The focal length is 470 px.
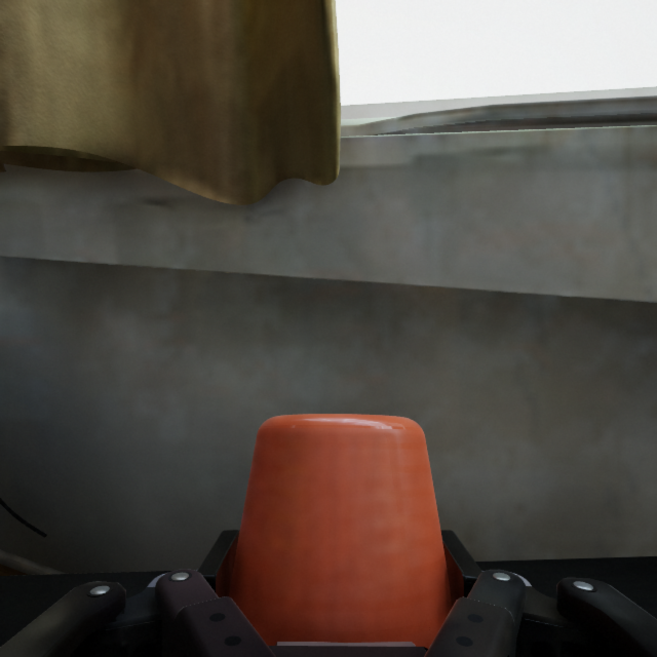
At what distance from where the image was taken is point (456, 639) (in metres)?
0.087

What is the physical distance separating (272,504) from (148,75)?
0.363 m

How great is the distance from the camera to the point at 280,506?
0.132 metres

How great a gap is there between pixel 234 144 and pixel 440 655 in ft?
1.443

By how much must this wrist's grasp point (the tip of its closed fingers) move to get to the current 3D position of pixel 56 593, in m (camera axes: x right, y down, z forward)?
(-0.170, 0.081, 0.115)

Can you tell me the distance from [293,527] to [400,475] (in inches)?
1.32

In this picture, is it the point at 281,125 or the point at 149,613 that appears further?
the point at 281,125

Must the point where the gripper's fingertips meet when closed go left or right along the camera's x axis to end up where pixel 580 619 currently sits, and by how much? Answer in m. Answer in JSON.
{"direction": "right", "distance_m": 0.055}

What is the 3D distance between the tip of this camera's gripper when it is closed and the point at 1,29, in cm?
32.4

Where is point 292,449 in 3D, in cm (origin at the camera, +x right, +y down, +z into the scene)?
(-1.1, 3.5, 13.6)

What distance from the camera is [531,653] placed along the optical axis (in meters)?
0.112

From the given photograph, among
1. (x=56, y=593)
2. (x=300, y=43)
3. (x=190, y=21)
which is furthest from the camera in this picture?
(x=190, y=21)

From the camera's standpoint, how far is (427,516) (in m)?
0.137

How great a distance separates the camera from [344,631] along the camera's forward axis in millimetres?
116

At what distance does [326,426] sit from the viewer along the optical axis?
0.136m

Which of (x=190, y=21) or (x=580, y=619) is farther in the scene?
(x=190, y=21)

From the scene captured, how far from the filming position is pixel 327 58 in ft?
1.048

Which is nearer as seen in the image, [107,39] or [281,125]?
[107,39]

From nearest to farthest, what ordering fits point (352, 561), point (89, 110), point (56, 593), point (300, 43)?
point (352, 561) < point (56, 593) < point (89, 110) < point (300, 43)

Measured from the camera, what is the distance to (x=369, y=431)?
0.444 ft

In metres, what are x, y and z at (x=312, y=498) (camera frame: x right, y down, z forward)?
(-0.004, 0.047, 0.129)

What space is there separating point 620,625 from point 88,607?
116 millimetres

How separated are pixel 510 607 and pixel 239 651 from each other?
0.062 m

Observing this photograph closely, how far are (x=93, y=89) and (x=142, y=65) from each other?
59 mm

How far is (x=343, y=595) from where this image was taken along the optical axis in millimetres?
119

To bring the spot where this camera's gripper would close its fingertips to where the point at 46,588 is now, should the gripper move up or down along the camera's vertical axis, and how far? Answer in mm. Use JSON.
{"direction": "down", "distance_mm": 80}

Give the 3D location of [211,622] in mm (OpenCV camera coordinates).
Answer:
(-23, 59, 93)
